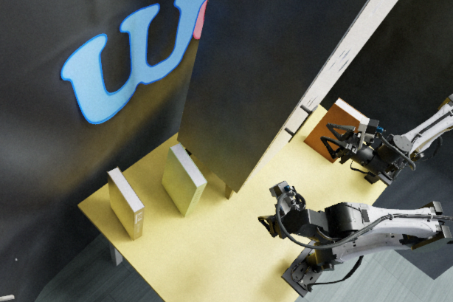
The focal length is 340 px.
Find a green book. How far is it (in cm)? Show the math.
Position in the image: (191, 185)
Edges: (167, 157), (197, 202)
Size in pixels = sqrt((197 - 167)^2 + (202 - 157)^2) = 54 px
Physical size: about 19.2 cm
Depth = focal length * physical size / size in pixels = 340 * 19.2 / 54 = 120.9 cm
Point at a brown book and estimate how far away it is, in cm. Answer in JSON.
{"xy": [119, 194], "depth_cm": 105.7}
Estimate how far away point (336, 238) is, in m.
0.781
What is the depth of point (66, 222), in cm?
145.3
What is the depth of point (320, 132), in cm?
146.8
